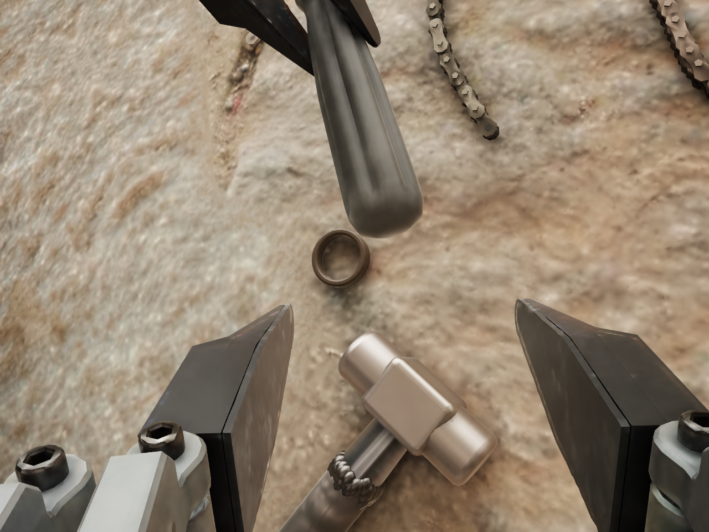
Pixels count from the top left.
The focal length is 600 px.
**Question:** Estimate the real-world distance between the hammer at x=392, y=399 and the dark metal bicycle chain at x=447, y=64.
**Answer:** about 0.175 meters

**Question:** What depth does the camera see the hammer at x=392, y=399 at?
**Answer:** about 0.276 meters

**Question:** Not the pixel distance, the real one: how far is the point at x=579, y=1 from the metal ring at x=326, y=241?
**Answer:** about 0.179 meters

